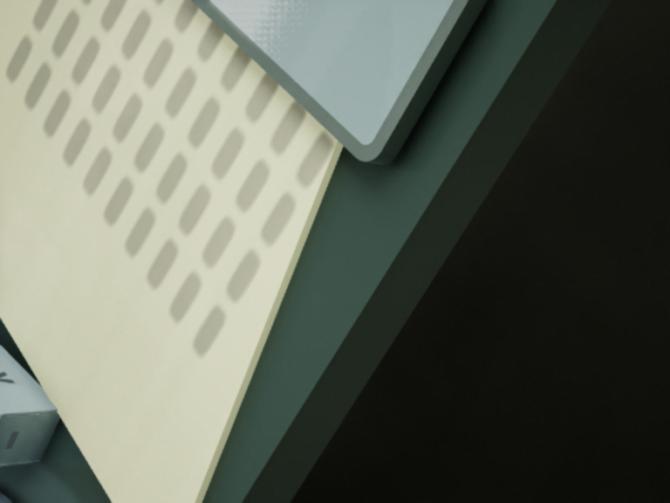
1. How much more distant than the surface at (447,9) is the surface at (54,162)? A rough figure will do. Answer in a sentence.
The depth of the surface at (54,162) minus the depth of the surface at (447,9) comes out to 14 centimeters.
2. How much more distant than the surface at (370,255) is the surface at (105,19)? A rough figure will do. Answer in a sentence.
The depth of the surface at (105,19) minus the depth of the surface at (370,255) comes out to 10 centimeters.
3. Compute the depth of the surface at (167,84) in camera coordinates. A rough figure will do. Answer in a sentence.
The camera is separated from the surface at (167,84) by 66 centimeters.
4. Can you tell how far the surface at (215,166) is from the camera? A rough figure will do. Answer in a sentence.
In this image, the depth of the surface at (215,166) is roughly 63 centimeters.
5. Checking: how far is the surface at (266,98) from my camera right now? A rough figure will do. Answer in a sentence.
The camera's distance to the surface at (266,98) comes out to 62 centimeters.
